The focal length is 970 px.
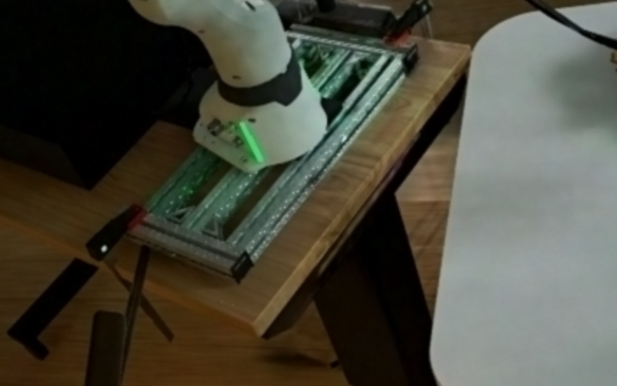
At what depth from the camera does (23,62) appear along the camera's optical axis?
5.761ft

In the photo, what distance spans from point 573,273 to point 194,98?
70.5cm

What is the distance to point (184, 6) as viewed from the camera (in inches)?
48.05

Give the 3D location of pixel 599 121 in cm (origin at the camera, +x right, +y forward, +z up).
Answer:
(41.5, 140.4, 10.3)

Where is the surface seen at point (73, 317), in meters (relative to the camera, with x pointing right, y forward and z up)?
(-0.613, 2.501, -0.326)

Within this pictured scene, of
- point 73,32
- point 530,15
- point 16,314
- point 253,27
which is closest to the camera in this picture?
point 253,27

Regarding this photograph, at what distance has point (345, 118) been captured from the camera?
4.911 feet

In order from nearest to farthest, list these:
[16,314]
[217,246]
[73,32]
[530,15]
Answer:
[217,246] → [530,15] → [73,32] → [16,314]

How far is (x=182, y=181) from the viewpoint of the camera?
1.506 m

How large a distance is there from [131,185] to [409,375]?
0.611 m

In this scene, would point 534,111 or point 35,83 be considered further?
point 35,83

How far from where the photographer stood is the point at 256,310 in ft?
4.335

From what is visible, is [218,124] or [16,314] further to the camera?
[16,314]

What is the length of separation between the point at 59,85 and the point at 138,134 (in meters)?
0.162

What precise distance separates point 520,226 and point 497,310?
14.1 cm

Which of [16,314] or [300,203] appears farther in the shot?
[16,314]

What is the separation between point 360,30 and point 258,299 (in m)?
0.535

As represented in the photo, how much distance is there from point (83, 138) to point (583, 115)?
78.3 cm

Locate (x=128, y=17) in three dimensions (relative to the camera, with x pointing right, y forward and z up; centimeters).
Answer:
(-33.0, 175.7, 32.1)

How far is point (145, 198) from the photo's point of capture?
155.7 cm

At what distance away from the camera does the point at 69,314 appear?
251.3cm

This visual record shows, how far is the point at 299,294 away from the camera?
1393mm

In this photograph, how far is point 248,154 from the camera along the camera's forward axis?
1464 millimetres
